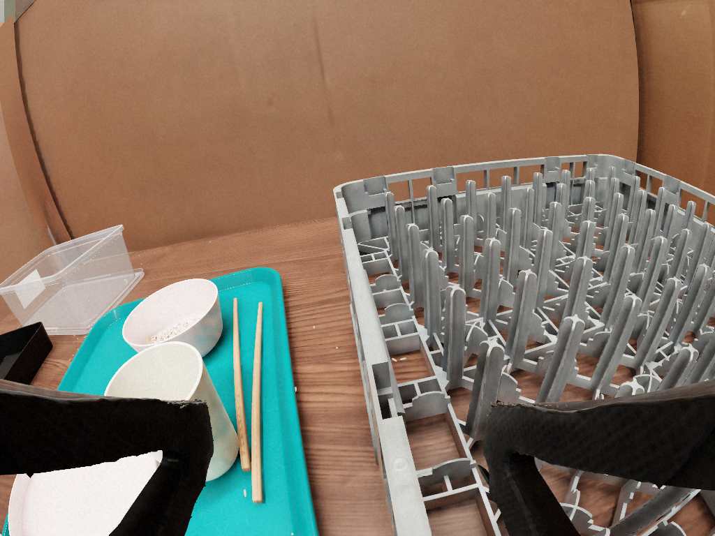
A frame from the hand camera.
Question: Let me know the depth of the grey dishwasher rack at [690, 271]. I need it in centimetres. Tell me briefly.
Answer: The grey dishwasher rack at [690, 271] sits about 23 cm away.

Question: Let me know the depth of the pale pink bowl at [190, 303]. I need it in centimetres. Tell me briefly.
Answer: The pale pink bowl at [190, 303] sits about 36 cm away.

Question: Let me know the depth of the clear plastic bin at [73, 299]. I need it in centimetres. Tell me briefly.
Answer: The clear plastic bin at [73, 299] sits about 36 cm away.

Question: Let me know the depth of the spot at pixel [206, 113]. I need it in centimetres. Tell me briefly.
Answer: The spot at pixel [206, 113] sits about 51 cm away.

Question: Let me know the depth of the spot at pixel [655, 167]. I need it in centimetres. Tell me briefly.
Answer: The spot at pixel [655, 167] sits about 49 cm away.

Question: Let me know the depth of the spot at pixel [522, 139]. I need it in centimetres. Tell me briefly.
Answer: The spot at pixel [522, 139] sits about 52 cm away.

